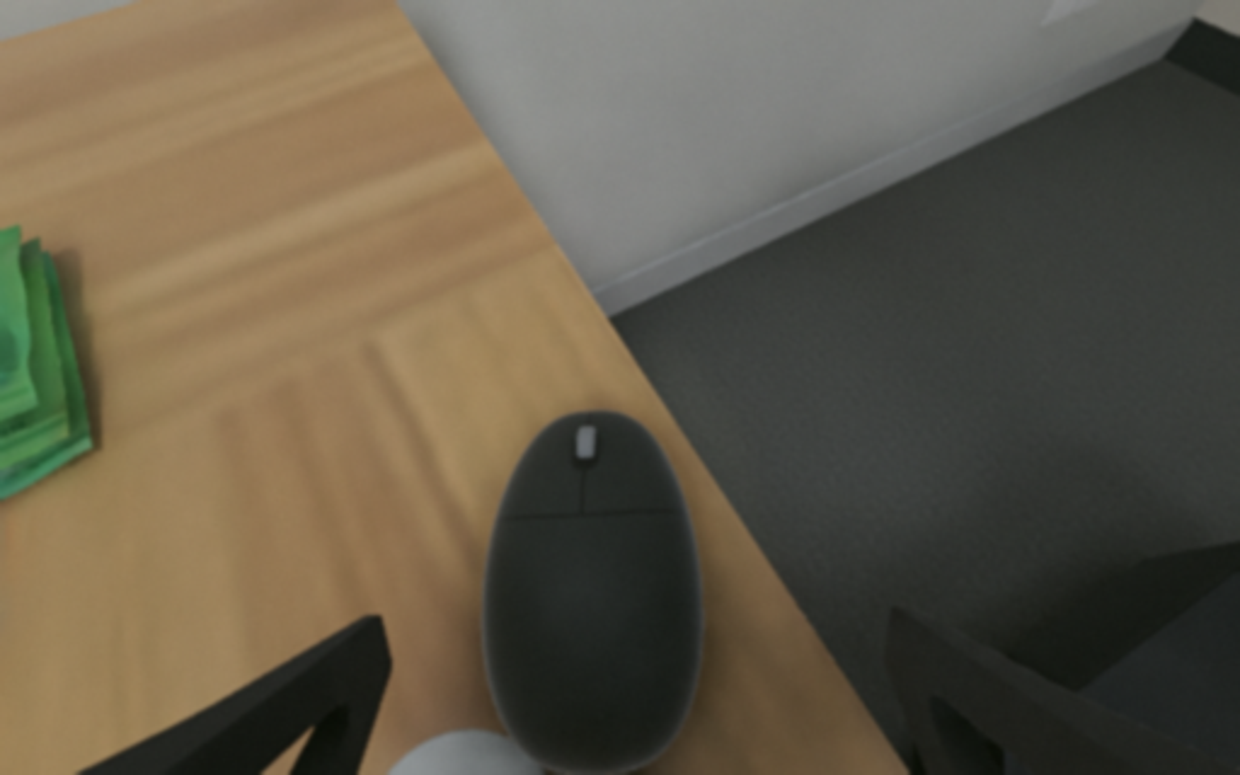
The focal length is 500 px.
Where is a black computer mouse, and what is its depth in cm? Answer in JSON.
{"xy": [618, 635], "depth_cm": 13.4}
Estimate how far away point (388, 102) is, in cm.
33.1
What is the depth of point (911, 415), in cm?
100.2
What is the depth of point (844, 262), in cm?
119.4
